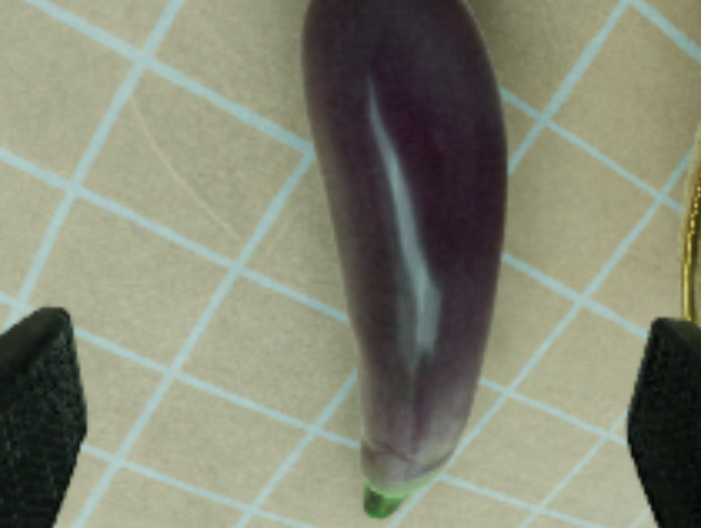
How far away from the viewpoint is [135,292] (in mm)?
213

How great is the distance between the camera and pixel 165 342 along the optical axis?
0.22 m

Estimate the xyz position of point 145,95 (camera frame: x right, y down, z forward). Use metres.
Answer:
(-0.050, -0.040, 0.187)

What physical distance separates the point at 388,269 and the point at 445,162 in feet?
0.09

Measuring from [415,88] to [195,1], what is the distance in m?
0.06

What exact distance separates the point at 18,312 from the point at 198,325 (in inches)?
1.99

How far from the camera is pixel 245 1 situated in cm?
18.1

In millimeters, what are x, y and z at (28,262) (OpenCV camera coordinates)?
(-85, 0, 203)

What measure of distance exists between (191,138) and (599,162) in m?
0.11

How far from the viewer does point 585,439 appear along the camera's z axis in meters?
0.27

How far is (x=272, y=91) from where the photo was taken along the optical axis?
0.632 ft

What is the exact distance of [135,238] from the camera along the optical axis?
0.20 m

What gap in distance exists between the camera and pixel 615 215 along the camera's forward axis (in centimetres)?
22.7

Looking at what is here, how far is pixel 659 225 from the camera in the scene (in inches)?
9.11

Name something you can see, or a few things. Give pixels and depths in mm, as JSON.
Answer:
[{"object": "purple eggplant", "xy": [435, 252], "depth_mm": 172}]
